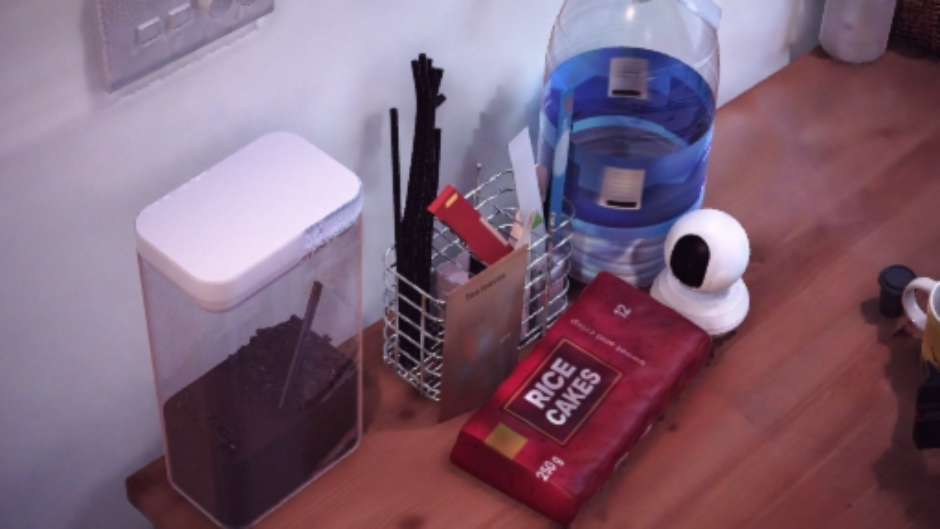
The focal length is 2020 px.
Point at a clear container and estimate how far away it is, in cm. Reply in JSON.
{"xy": [276, 375], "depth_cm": 154.4}
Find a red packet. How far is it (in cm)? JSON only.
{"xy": [514, 436], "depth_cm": 167.0}
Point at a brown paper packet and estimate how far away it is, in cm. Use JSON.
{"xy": [474, 324], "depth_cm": 167.0}
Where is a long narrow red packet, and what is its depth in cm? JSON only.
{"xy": [480, 237], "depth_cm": 167.0}
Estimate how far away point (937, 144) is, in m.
2.007
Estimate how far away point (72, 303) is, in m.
1.535
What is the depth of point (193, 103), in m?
1.507
